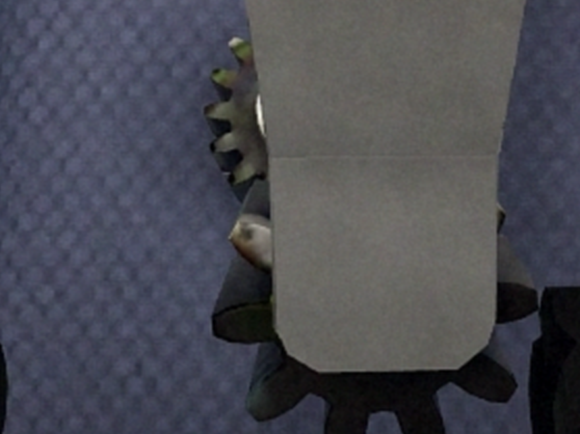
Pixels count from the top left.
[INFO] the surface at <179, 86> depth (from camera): 327mm
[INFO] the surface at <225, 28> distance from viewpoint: 329mm
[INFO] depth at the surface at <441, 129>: 104mm
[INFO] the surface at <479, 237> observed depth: 108mm
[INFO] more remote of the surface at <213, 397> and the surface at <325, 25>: the surface at <213, 397>
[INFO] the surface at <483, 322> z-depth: 109mm
